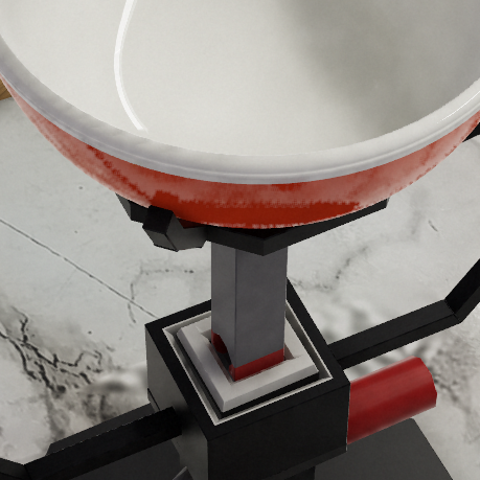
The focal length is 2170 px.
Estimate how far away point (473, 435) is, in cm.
71.0
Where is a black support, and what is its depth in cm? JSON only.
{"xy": [281, 443], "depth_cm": 56.2}
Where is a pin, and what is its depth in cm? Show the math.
Location: (372, 394)
Edge pixels: (373, 371), (395, 423)
Apparent size = sqrt((395 - 373)^2 + (423 - 371)^2) = 56 px
Actual size: about 1.6 cm
Distance from the camera = focal length * actual size / apparent size = 2170 * 1.6 / 56 = 62.0 cm
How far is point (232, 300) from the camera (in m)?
0.529
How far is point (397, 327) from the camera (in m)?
0.589
